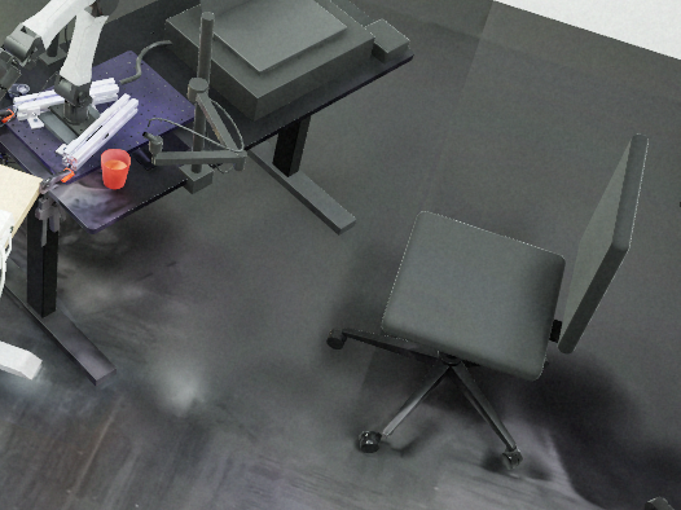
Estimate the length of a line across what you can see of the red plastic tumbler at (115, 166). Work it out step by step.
Physical size ≈ 10.1 cm
Edge pixels: (115, 148), (115, 188)
Apparent size = 188 - 148 = 40 px
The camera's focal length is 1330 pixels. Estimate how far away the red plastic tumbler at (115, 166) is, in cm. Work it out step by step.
Depth = focal length * physical size / apparent size = 1330 * 10.1 / 40 = 335.8 cm
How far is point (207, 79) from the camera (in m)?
3.105
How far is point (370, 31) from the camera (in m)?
3.840
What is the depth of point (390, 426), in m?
3.830
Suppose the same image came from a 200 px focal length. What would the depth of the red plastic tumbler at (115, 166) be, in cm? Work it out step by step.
Depth = focal length * physical size / apparent size = 200 * 10.1 / 40 = 50.5 cm
